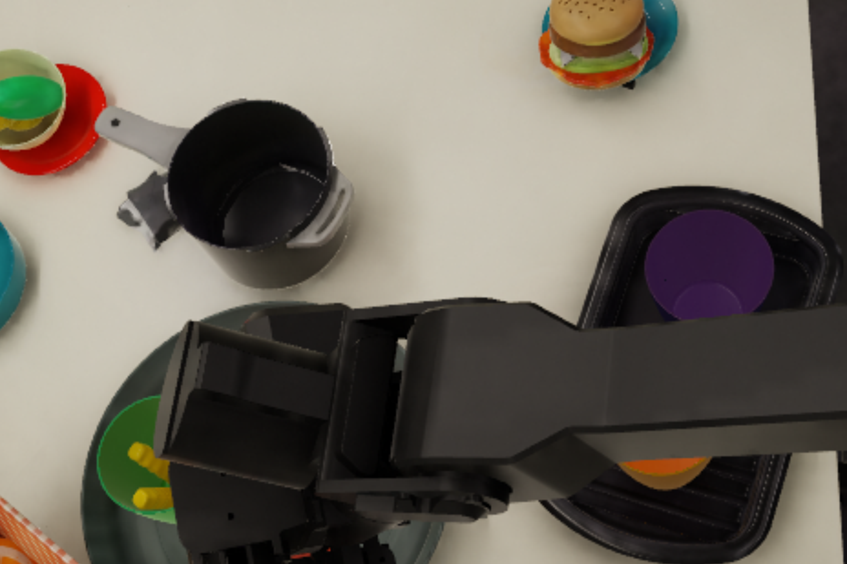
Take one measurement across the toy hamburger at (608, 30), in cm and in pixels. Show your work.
Physical size ≈ 7.1 cm
Edges: (547, 30), (649, 30)
Apparent size = 649 - 547 = 102 px
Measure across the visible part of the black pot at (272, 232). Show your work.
Physical size ≈ 11.2 cm
Edges: (179, 221), (299, 109)
Apparent size = sqrt((299 - 179)^2 + (221 - 109)^2) = 164 px
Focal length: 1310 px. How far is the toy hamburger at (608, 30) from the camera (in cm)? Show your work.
Depth = focal length * physical size / apparent size = 1310 * 7.1 / 102 = 91.2 cm
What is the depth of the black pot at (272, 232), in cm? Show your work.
Depth = focal length * physical size / apparent size = 1310 * 11.2 / 164 = 89.5 cm
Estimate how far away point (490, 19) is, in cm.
98.9
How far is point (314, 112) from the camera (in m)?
0.986
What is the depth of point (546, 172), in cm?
93.7
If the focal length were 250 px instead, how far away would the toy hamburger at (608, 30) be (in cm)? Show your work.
Depth = focal length * physical size / apparent size = 250 * 7.1 / 102 = 17.4 cm
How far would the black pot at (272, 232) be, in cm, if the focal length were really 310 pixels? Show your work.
Depth = focal length * physical size / apparent size = 310 * 11.2 / 164 = 21.2 cm
